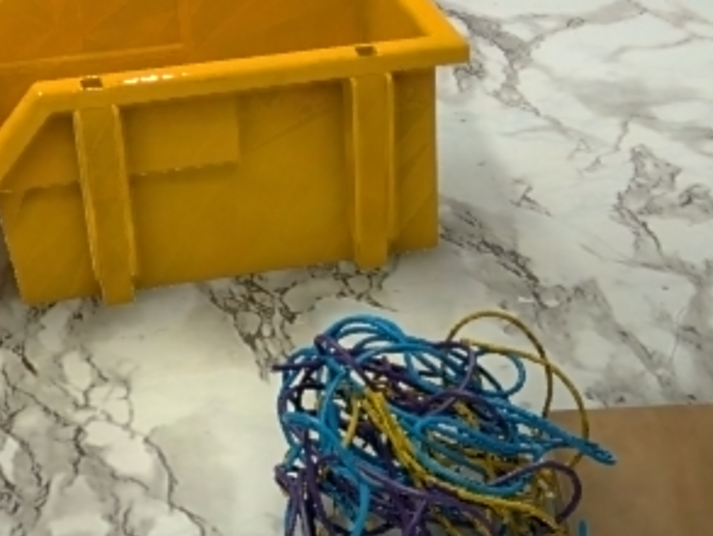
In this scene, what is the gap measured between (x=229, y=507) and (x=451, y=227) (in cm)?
18.3

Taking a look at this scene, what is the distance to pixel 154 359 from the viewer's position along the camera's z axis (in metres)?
0.51

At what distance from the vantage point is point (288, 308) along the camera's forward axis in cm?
54.0

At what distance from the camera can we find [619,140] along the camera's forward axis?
2.147ft

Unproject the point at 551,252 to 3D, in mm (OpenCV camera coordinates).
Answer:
(69, -6, 569)

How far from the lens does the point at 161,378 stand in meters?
0.50

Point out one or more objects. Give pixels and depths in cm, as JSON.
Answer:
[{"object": "blue cable", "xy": [565, 442], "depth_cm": 40.3}, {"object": "yellow cable", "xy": [414, 471], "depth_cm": 38.2}, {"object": "orange bin", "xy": [319, 54], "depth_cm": 52.2}]

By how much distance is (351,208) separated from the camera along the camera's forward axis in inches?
21.63

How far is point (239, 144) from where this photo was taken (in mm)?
536

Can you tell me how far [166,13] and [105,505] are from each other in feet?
0.77

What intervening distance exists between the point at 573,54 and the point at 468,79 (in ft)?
0.18

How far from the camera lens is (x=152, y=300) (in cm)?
54.7

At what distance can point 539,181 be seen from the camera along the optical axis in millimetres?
622

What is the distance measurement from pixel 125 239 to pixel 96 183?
2.3 centimetres

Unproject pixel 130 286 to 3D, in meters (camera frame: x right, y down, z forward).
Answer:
(-0.076, 0.006, 0.541)
